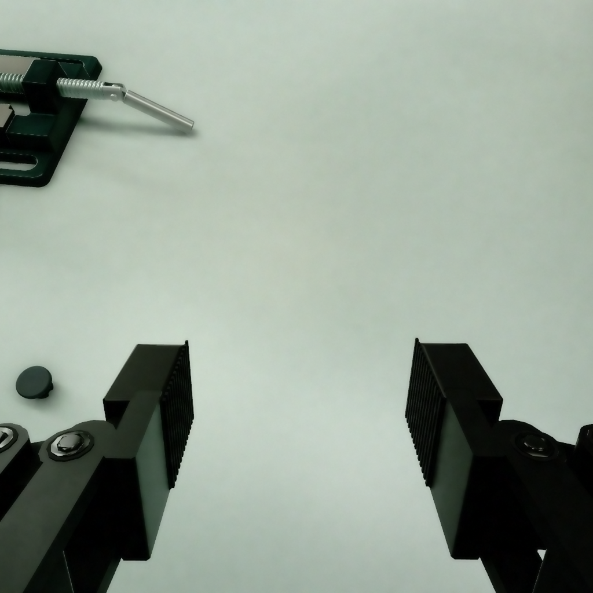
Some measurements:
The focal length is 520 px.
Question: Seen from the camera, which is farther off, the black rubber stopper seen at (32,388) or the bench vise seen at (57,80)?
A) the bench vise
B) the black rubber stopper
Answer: A) the bench vise

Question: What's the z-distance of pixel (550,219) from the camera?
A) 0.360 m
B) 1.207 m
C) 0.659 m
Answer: A) 0.360 m

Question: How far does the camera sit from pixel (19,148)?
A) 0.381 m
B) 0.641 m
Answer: A) 0.381 m

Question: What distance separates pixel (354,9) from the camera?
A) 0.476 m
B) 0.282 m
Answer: A) 0.476 m

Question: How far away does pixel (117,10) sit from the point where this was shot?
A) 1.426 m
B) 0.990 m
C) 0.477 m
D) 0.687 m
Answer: C) 0.477 m

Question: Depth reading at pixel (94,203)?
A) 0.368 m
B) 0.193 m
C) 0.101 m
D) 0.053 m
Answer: A) 0.368 m

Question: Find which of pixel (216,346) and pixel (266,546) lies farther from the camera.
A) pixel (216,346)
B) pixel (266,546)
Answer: A) pixel (216,346)

